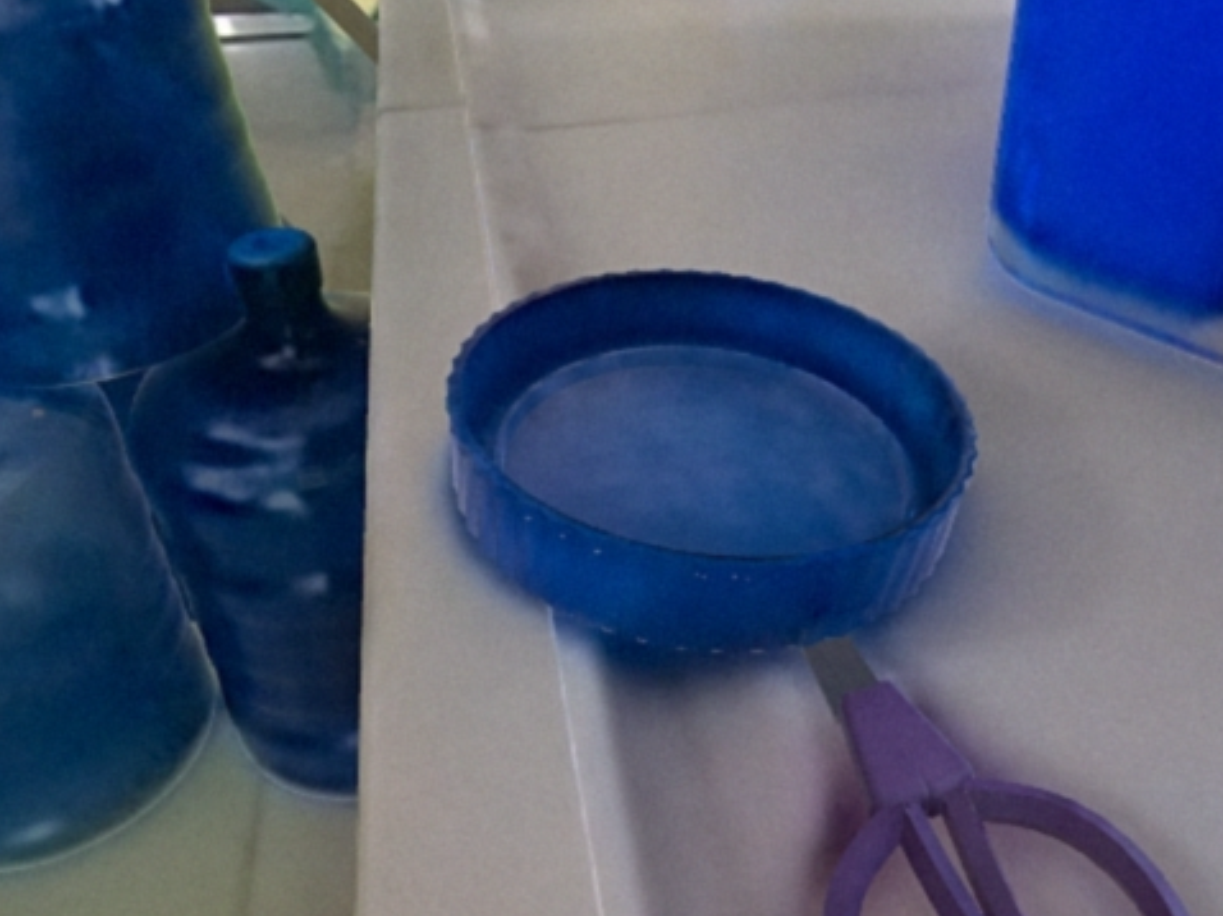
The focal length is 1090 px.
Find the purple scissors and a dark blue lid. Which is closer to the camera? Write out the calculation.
Purple scissors: pixel (901, 812), depth ≈ 18.5 cm
Dark blue lid: pixel (786, 530), depth ≈ 24.3 cm
Depths: 18.5 < 24.3
Closer: purple scissors
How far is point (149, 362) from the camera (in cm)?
76.1
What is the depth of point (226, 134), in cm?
76.9
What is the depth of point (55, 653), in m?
0.804
